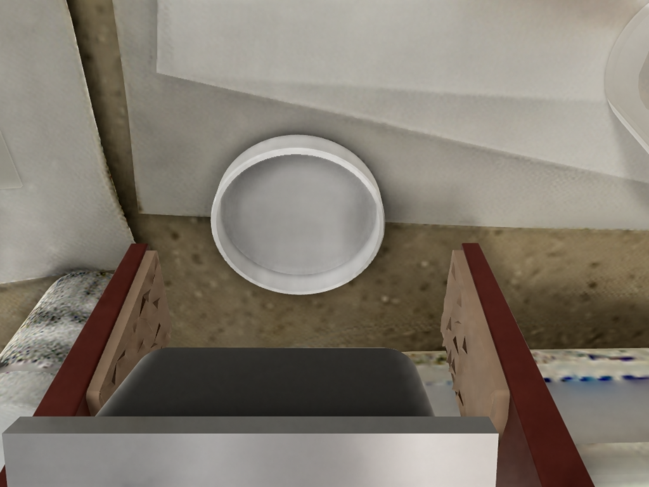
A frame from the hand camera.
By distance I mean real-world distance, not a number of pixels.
How much distance lies between pixel <321, 305> and pixel <496, 341>, point to point? Answer: 9 cm
Need to know the nearer one: pixel <547, 465> or pixel <468, 99>. Answer: pixel <547, 465>
does pixel <227, 250> sit further than 37 cm away from the lens Answer: nope
how far apart pixel <468, 99> and pixel <547, 465> Answer: 9 cm
